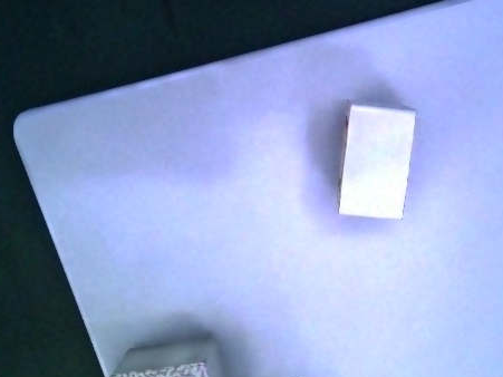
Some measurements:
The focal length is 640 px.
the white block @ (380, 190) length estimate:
0.036m.
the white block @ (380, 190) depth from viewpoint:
0.203m.
